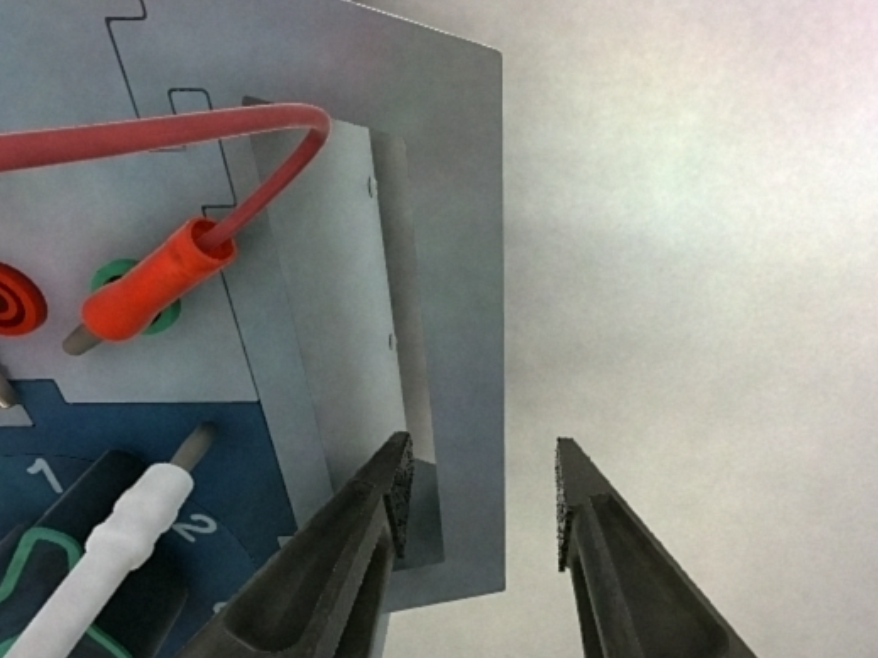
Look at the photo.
* **the spot at pixel <743, 400> or the spot at pixel <743, 621> closer to end-of-arm tool:** the spot at pixel <743, 400>
* **sideways move to the spot at pixel <342, 266>:** left 3.2 cm
* **the spot at pixel <342, 266> observed depth:** 12.0 cm
